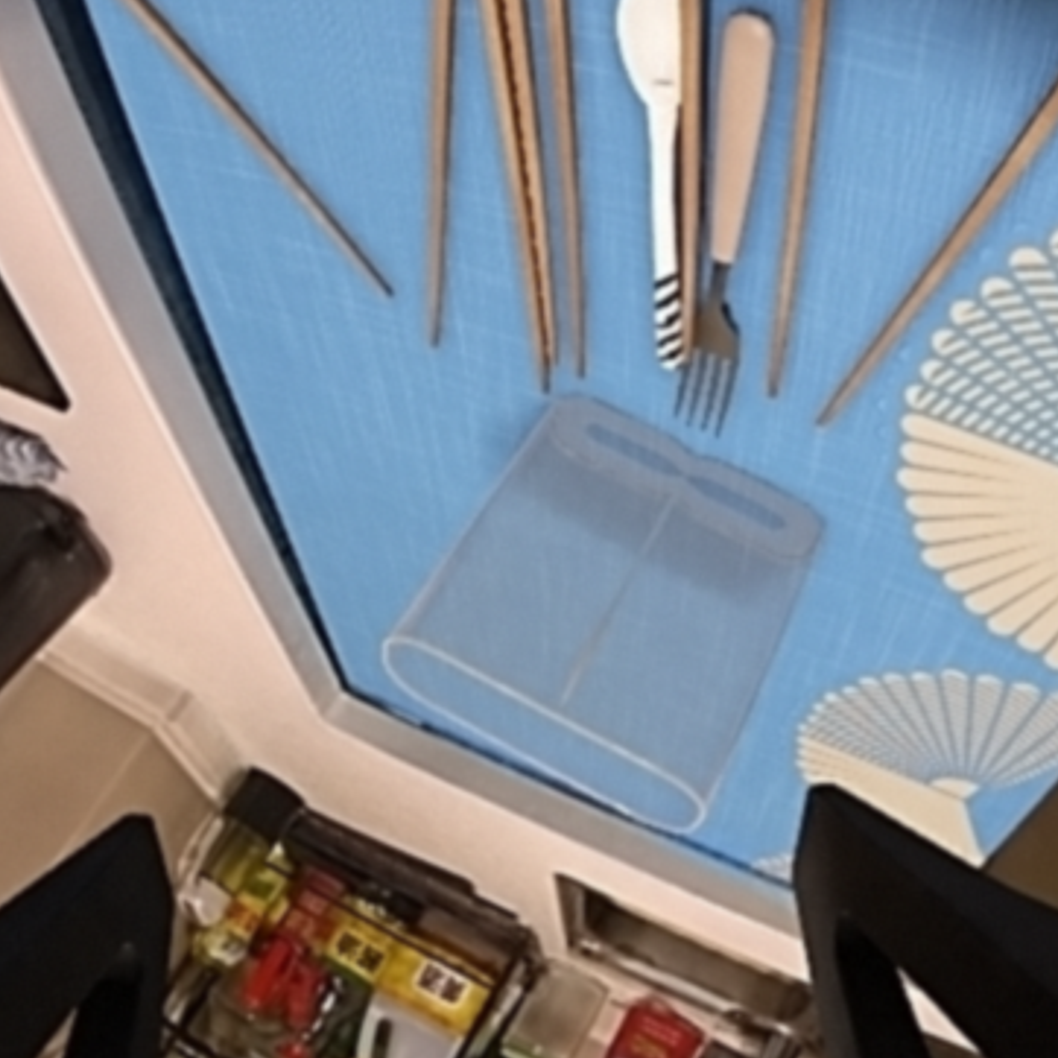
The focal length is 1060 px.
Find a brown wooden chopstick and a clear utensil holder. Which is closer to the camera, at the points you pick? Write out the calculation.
Brown wooden chopstick: at (813, 21), depth ≈ 26.9 cm
Clear utensil holder: at (565, 571), depth ≈ 42.3 cm
Comparison: 26.9 < 42.3
Answer: brown wooden chopstick
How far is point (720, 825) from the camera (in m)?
0.77
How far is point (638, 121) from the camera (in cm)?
34.1
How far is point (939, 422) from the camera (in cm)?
36.9
